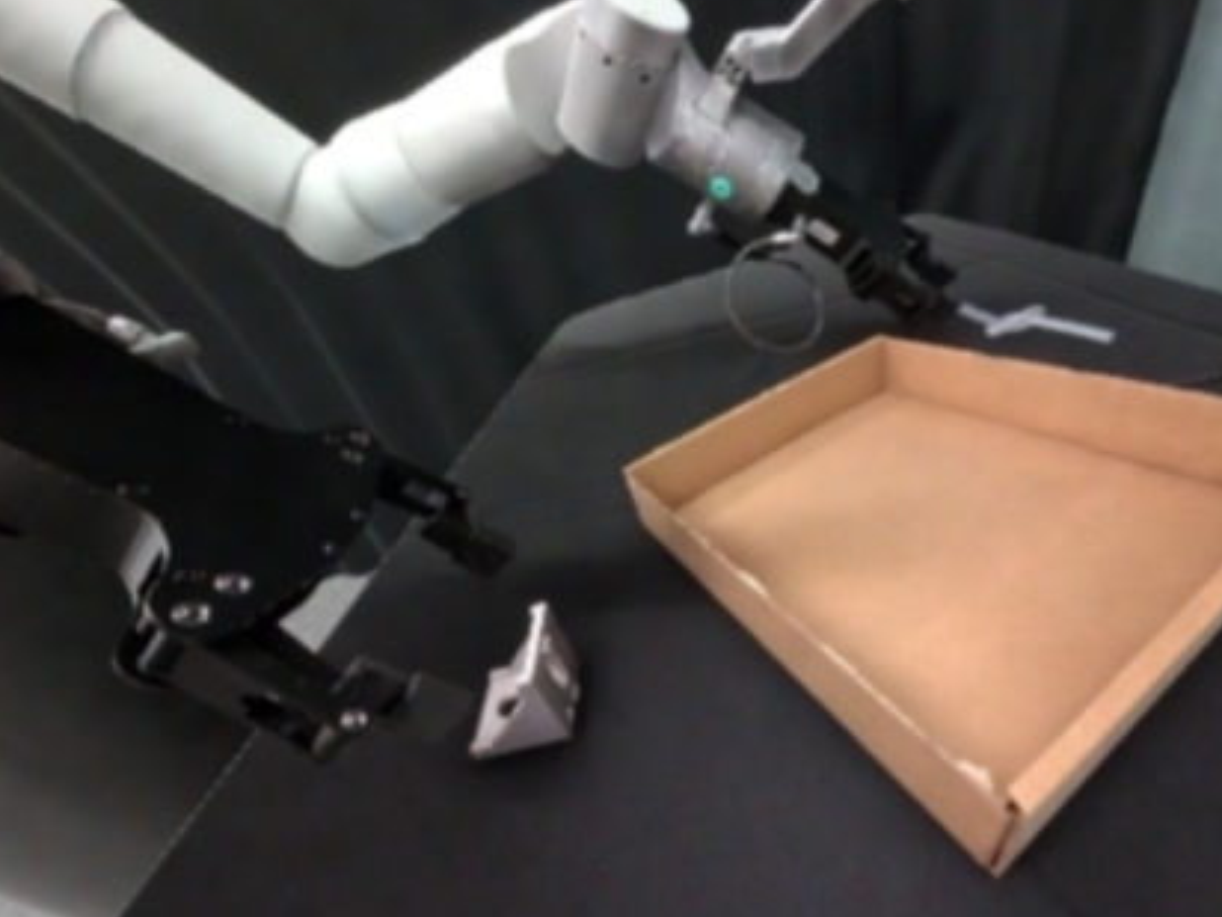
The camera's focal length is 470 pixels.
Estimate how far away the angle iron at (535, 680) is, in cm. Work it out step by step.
Physical span ≈ 4.9 cm
Edge pixels: (519, 747), (552, 617)
Span in the image = √((552 − 519)² + (747 − 617)²) = 134 px
Depth = focal length × physical span ÷ span in the image = 470 × 4.9 ÷ 134 = 17.2 cm
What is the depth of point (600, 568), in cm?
26.0
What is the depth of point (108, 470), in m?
0.109
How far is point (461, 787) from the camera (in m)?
0.178
